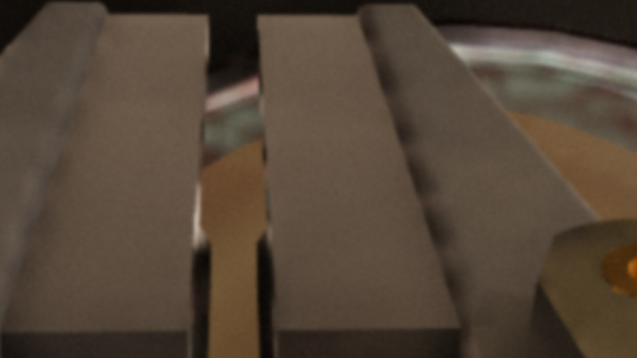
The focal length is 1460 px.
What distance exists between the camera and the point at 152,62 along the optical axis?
3.79 inches

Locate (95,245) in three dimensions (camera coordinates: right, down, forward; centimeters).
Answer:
(-1.0, 0.3, 6.7)

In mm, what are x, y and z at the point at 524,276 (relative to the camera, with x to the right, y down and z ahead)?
(9, 4, 62)

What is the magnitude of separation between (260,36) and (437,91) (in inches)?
0.77

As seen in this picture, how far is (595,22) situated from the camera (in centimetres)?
13.4

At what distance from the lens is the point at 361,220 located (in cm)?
7.1

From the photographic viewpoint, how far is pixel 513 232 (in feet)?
0.219

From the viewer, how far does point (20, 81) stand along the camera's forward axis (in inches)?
3.48

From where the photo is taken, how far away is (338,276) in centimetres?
6.4

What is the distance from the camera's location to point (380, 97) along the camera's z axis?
90 mm

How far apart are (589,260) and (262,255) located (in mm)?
61

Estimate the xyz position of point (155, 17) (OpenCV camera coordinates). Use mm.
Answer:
(-12, -12, 108)

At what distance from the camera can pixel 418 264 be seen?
0.066 meters

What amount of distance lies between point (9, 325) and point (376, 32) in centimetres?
4.8

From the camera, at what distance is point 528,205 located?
2.76 inches
